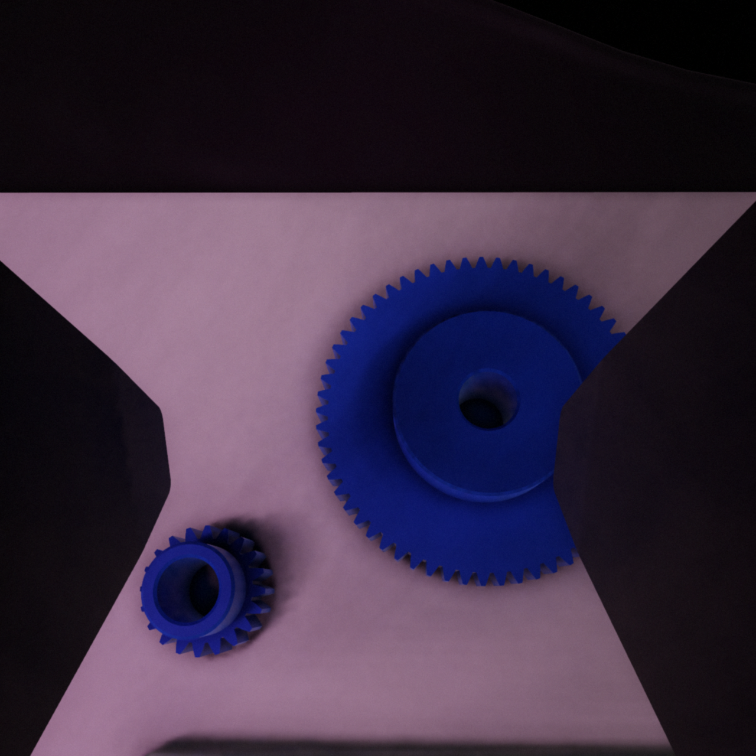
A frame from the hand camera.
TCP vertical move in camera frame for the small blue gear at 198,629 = down
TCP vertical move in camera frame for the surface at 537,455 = down
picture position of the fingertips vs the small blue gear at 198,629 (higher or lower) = higher
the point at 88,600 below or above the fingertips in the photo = below
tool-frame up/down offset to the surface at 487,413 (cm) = 2.1 down
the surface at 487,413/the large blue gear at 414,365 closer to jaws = large blue gear at 414,365
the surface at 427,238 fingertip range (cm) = 7.7
